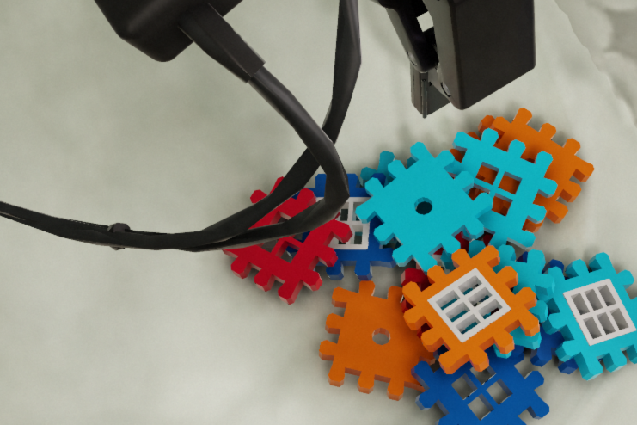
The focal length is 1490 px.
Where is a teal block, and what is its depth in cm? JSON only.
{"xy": [444, 192], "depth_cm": 63.4}
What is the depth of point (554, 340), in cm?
61.6
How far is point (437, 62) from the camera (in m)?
0.455
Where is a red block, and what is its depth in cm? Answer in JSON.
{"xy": [309, 255], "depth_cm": 63.9}
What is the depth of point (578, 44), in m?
0.702
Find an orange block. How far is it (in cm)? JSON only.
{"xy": [498, 331], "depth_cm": 59.9}
